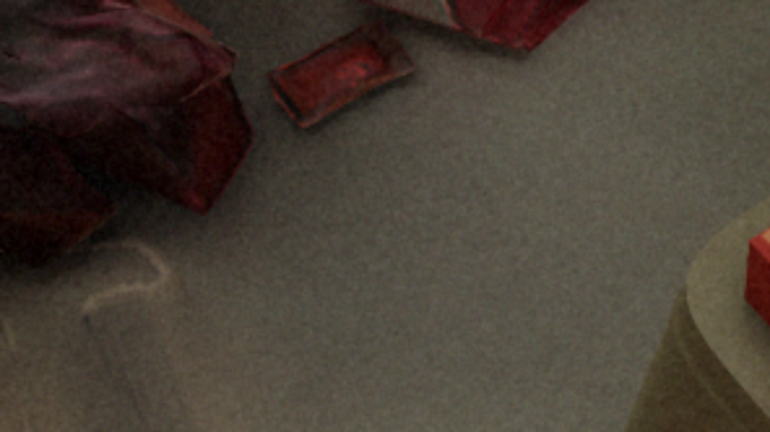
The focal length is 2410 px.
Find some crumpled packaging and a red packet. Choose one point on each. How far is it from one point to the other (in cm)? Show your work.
Crumpled packaging: at (94, 48), depth ≈ 162.8 cm
Red packet: at (357, 74), depth ≈ 172.3 cm
Gap across the image ≈ 18.6 cm
Depth gap = 172.3 - 162.8 = 9.5 cm
Total distance = sqrt(gap across the image^2 + depth gap^2) = sqrt(18.6^2 + 9.5^2) = 20.9 cm
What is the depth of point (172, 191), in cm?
169.4
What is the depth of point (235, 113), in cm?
170.1
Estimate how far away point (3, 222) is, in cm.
164.7
